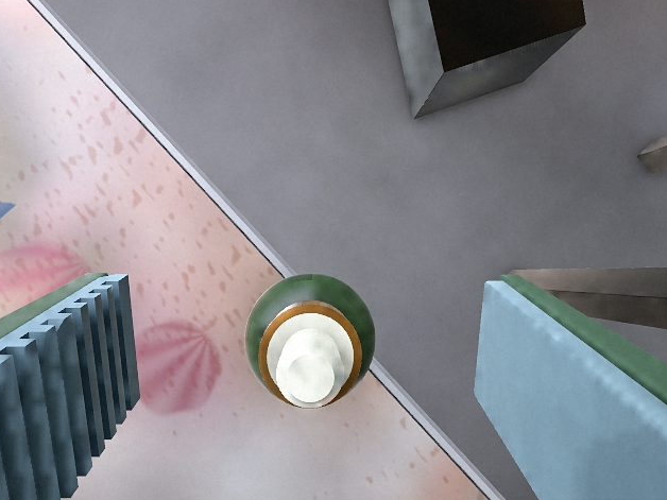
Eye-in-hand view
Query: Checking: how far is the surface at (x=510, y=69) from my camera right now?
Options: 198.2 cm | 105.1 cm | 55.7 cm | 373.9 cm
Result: 55.7 cm
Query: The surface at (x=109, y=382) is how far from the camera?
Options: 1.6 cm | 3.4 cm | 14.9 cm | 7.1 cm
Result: 7.1 cm
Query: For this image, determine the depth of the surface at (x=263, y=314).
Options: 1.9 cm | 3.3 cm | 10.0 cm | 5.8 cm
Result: 10.0 cm
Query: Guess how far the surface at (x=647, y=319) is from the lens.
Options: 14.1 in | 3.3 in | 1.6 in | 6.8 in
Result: 14.1 in
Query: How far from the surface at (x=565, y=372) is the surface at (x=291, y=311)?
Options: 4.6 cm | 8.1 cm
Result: 4.6 cm
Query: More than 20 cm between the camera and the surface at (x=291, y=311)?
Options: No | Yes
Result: No
